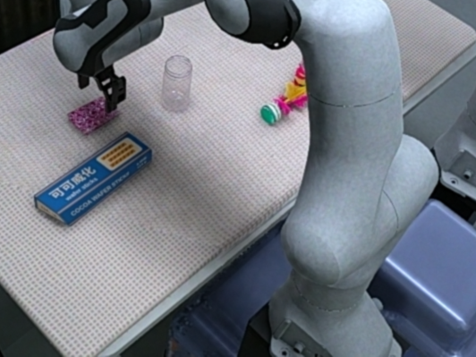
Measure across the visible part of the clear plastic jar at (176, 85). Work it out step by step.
Physical span: about 11.4 cm
Edge pixels: (173, 110), (180, 55)
Span in pixels = sqrt((180 - 173)^2 + (110 - 55)^2) = 55 px
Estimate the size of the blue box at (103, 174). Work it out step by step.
Physical span: about 21.8 cm
Edge pixels: (47, 214), (145, 145)
Span in pixels = sqrt((145 - 47)^2 + (214 - 145)^2) = 120 px
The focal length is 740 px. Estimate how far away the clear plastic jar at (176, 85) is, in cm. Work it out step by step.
Distance = focal length * physical span / span in pixels = 740 * 11.4 / 55 = 153.4 cm
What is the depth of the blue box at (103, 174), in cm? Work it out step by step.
Distance = focal length * physical span / span in pixels = 740 * 21.8 / 120 = 134.4 cm
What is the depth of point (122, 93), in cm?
132.7
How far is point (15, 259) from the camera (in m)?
1.237
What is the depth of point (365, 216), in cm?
87.4
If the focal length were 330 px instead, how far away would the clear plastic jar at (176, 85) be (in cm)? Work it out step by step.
Distance = focal length * physical span / span in pixels = 330 * 11.4 / 55 = 68.4 cm
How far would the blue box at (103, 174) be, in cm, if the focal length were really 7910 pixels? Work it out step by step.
Distance = focal length * physical span / span in pixels = 7910 * 21.8 / 120 = 1437.0 cm
